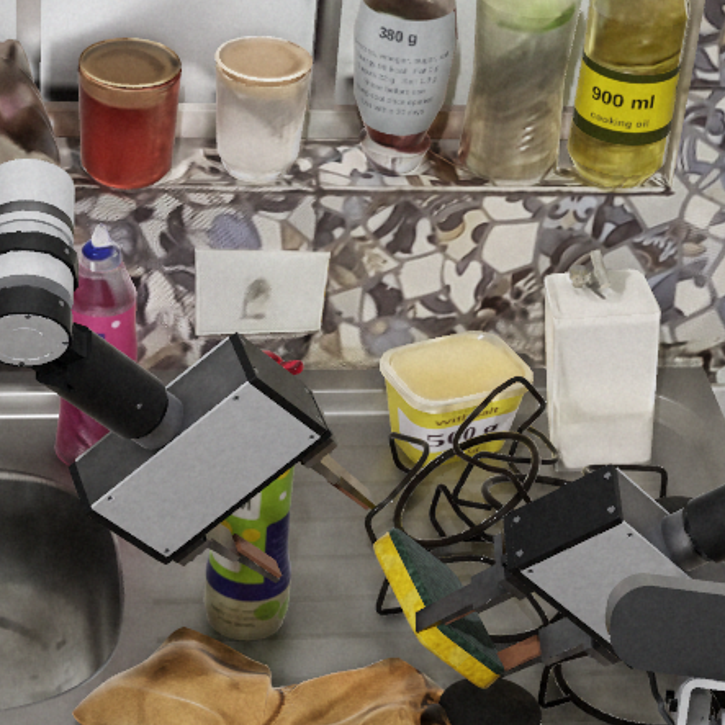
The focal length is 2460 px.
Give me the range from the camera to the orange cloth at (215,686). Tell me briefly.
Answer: The depth is 1.82 metres.
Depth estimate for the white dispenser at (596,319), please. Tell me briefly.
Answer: Close to 2.09 metres.
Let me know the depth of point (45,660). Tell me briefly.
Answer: That's 2.06 metres.
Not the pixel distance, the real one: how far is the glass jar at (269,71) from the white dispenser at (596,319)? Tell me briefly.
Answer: My estimate is 0.35 metres.
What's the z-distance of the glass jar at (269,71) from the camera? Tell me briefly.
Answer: Its depth is about 2.03 metres.
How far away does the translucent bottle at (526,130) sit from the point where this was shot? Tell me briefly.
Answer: I'd estimate 2.10 metres.
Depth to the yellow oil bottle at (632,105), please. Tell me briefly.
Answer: Approximately 2.07 metres.
